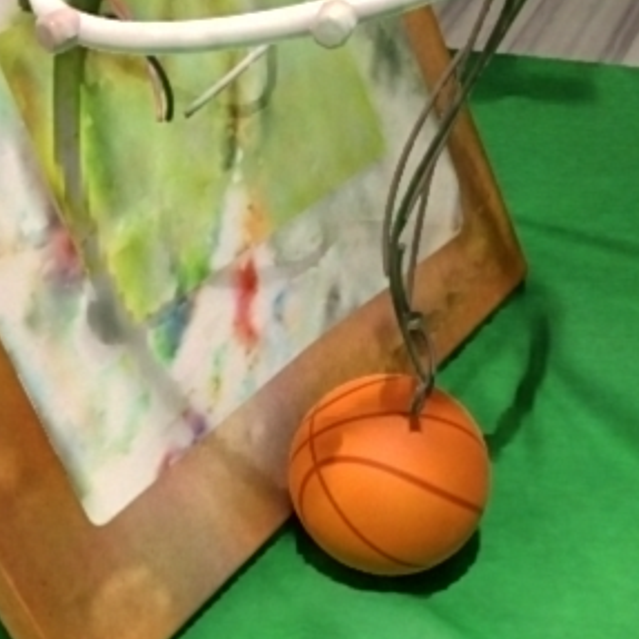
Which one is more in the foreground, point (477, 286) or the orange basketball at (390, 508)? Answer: the orange basketball at (390, 508)
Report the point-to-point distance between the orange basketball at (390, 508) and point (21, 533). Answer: 10.2 cm
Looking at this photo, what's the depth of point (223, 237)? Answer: 40.1 cm
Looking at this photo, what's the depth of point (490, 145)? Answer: 60.7 cm
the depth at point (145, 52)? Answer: 27.1 cm
